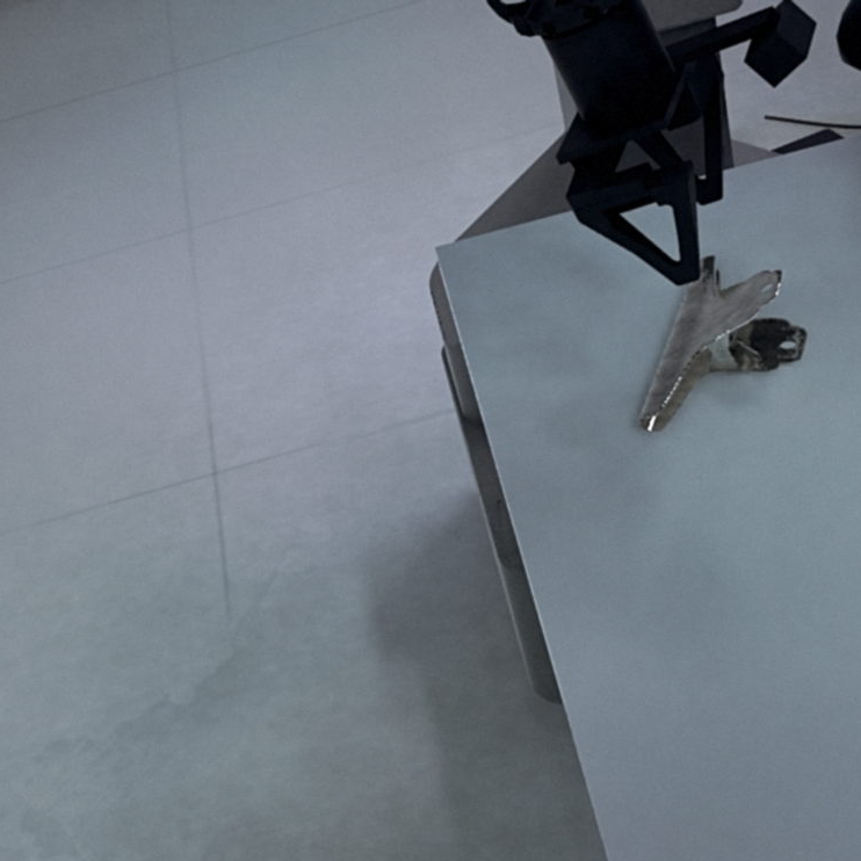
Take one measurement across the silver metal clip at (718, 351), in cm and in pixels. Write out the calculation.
True span ≈ 6.9 cm
Edge pixels: (670, 333), (770, 371)
Apparent span = √((770 - 670)² + (371 - 333)²) = 107 px
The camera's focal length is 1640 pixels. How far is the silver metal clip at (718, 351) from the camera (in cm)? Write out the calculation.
Distance = focal length × true span / apparent span = 1640 × 6.9 / 107 = 105.8 cm
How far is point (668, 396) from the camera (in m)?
0.96
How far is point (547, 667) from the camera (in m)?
1.73
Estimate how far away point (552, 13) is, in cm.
87.9
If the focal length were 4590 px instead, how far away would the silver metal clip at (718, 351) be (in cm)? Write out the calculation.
Distance = focal length × true span / apparent span = 4590 × 6.9 / 107 = 296.0 cm
